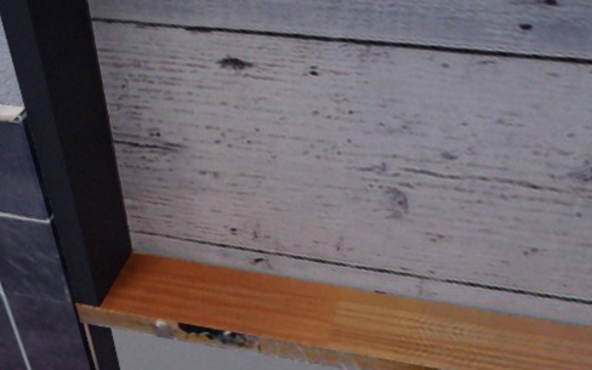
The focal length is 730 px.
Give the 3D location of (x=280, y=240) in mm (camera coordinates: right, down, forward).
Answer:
(-7, 24, 320)

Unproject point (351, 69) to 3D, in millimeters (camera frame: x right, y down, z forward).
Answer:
(20, -41, 261)

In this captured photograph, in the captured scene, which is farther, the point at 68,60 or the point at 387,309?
the point at 387,309

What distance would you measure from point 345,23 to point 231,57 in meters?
0.046

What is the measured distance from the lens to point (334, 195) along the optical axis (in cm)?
29.8

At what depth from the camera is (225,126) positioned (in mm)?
289

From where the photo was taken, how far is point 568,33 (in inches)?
9.31

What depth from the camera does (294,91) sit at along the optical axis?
272 millimetres

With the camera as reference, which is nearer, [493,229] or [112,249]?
[493,229]

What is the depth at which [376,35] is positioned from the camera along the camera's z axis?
251mm

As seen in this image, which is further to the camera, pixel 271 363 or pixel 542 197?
pixel 271 363

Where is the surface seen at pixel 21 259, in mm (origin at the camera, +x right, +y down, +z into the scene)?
(-117, 32, 308)

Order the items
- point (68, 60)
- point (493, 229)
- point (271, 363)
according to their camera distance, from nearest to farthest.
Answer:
point (68, 60)
point (493, 229)
point (271, 363)

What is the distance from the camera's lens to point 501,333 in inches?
12.08

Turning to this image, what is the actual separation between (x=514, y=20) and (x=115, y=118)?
16.0 centimetres

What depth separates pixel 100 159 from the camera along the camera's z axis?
0.299 m

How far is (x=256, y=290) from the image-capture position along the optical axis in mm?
326

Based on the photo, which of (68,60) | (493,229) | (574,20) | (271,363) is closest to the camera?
(574,20)

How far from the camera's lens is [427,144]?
27.3 centimetres

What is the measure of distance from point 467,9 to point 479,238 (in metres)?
0.098

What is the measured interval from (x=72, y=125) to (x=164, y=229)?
0.255 feet

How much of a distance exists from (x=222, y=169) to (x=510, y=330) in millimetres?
137
